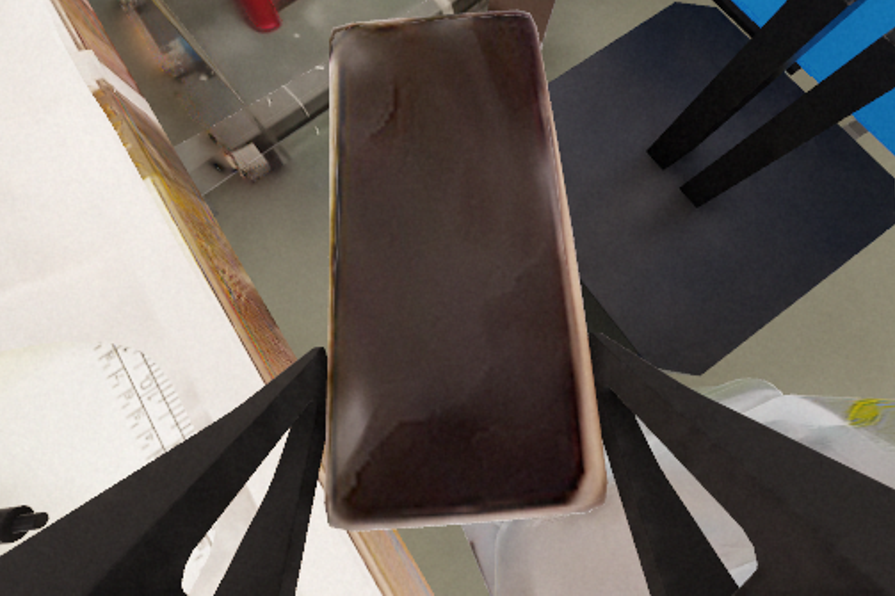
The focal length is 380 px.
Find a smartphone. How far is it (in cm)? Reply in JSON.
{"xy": [445, 346], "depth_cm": 10.6}
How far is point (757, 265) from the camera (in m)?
0.685
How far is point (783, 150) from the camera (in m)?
0.518
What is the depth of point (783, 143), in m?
0.513
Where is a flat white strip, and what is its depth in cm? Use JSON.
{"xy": [57, 212], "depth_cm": 18.1}
